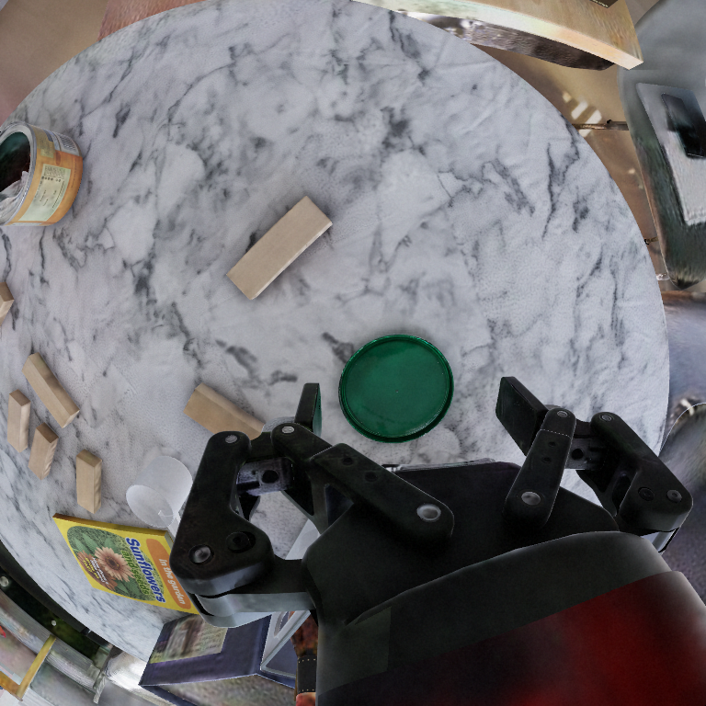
From where the picture was taken, the yellow book at (105, 547) is about 12.0 inches away.
From where the picture was taken, the green lid at (384, 390) is about 10.1 inches away.
From where the picture was taken, the white scoop at (151, 493) is about 10.6 inches away.
From where the picture was taken, pixel (582, 423) is about 4.6 inches away.
From where the picture was taken, the wooden block at (41, 385) is about 9.5 inches away.
From where the picture was taken, pixel (134, 243) is about 9.0 inches away.
